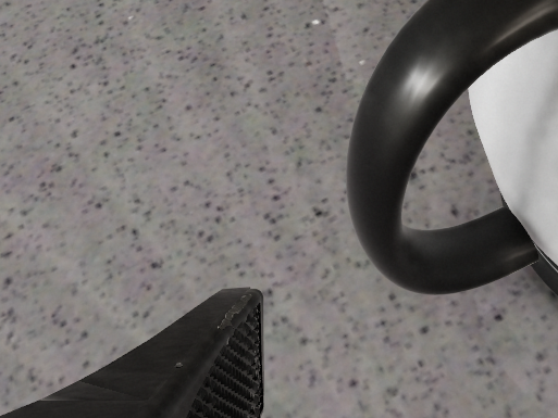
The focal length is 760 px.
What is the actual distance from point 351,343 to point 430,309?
32 mm

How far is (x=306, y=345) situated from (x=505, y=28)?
6.88 inches

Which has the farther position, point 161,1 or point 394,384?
point 161,1

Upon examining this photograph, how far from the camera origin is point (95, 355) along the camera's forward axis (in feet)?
1.001

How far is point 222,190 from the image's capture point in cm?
33.0

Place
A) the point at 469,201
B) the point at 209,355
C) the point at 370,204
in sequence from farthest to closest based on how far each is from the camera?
1. the point at 469,201
2. the point at 370,204
3. the point at 209,355

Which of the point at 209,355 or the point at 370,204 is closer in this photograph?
the point at 209,355

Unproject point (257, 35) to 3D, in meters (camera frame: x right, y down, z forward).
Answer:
(-0.010, -0.085, 0.370)

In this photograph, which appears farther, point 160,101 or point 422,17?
point 160,101

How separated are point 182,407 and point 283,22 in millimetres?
305

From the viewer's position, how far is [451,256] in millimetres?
224

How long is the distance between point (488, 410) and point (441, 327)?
0.113ft

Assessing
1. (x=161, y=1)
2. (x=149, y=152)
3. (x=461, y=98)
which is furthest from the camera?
(x=161, y=1)

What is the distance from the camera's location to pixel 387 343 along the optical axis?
280 mm

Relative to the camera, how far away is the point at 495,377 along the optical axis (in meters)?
0.265

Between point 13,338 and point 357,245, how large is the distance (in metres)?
0.139

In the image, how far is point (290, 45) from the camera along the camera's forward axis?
1.187 feet

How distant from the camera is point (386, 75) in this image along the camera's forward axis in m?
0.152

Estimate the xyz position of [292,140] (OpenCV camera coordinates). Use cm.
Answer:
(0.6, -3.0, 33.4)

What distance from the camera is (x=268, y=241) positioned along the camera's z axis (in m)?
0.312

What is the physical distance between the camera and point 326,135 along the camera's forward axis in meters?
0.332

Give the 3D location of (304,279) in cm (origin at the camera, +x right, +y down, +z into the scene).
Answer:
(1.0, 2.8, 30.1)

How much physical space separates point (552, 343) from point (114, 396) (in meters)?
0.217
